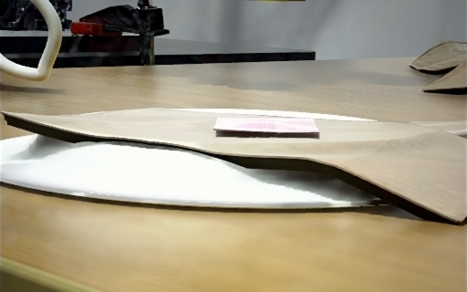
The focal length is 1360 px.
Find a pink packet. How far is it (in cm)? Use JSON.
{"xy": [289, 122], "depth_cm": 48.1}
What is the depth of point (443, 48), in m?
1.017
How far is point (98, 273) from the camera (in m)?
0.314
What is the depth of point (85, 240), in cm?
35.1
